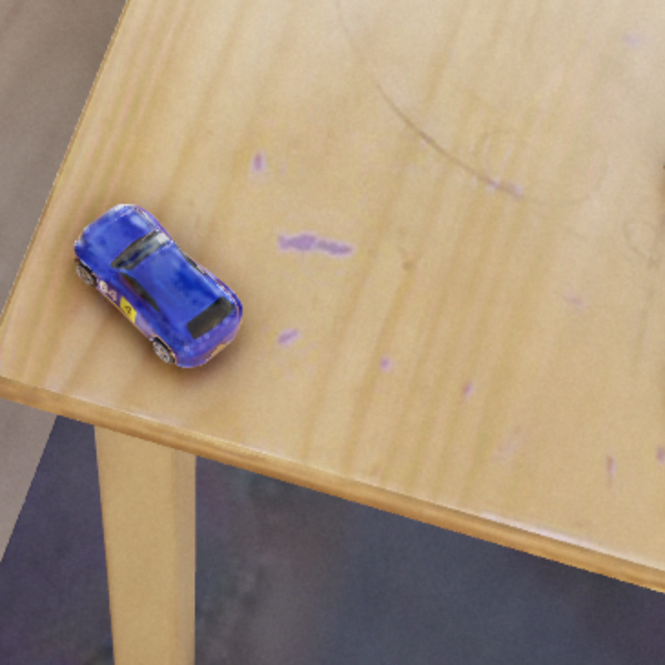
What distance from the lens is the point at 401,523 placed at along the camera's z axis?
1.36 metres

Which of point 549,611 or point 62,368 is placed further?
point 549,611

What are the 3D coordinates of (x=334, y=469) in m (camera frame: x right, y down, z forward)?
(0.001, 0.048, 0.795)

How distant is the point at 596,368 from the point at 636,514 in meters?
0.06

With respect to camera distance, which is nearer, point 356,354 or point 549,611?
point 356,354

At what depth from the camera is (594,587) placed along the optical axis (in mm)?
1355

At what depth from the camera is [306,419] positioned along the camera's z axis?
803 mm

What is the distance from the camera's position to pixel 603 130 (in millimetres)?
867

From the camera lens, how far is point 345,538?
1.36 meters

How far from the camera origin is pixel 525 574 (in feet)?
4.45

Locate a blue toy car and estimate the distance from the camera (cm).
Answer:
(192, 312), 79.4 cm

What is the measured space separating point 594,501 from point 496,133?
0.506 ft

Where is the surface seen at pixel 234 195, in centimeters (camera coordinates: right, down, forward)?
(-3.7, -5.1, 84.2)

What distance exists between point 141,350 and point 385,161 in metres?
0.12

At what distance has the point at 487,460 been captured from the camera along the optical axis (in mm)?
801

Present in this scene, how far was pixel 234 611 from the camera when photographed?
1.33 m

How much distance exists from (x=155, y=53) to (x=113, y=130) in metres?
0.04
